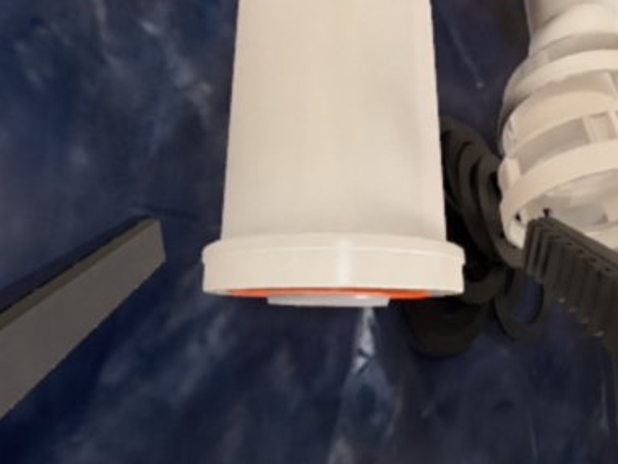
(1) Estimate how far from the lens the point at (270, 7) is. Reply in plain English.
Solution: The point at (270, 7) lies at roughly 113 mm from the camera.
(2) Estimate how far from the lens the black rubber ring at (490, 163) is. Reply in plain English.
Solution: The black rubber ring at (490, 163) lies at roughly 204 mm from the camera.
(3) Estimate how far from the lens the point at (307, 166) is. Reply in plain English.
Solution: The point at (307, 166) lies at roughly 96 mm from the camera.
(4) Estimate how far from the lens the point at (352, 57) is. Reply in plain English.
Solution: The point at (352, 57) lies at roughly 102 mm from the camera.
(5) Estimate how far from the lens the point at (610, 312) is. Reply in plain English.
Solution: The point at (610, 312) lies at roughly 61 mm from the camera.
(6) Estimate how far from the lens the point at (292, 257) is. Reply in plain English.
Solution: The point at (292, 257) lies at roughly 88 mm from the camera.
